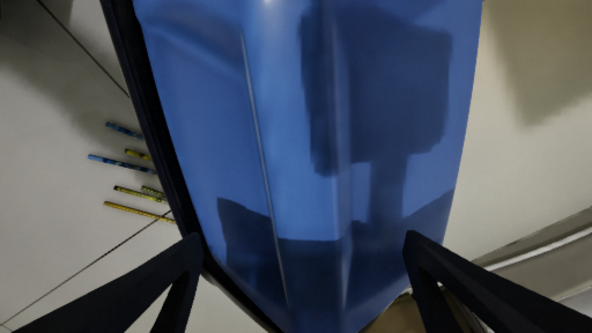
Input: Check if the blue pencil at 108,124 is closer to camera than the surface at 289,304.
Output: No
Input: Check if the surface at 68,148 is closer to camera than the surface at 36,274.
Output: Yes
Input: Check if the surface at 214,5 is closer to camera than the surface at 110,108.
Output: Yes
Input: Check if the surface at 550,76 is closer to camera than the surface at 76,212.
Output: Yes
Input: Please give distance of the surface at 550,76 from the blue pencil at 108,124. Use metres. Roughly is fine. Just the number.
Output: 0.63
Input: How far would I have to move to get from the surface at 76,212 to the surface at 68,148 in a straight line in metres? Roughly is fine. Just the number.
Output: 0.12
